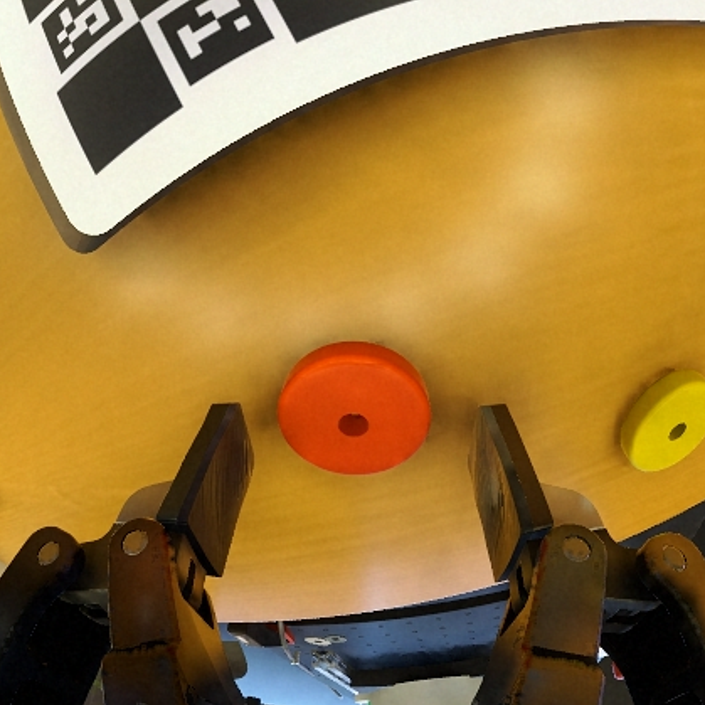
Query: From the fingertips, how far forward (along the gripper axis) is point [439, 635]?
Result: Moving straight along its axis, the tool tip reaches the level of point [439, 635] after 45 millimeters.
Query: how much do we shift the wrist sideways to center the fingers on point [439, 635]
Result: With respect to the gripper tips, the lateral displacement of point [439, 635] is 66 millimeters right.
Query: fingertips to point [700, 519] under 100 millimeters? Yes or no?
Result: No
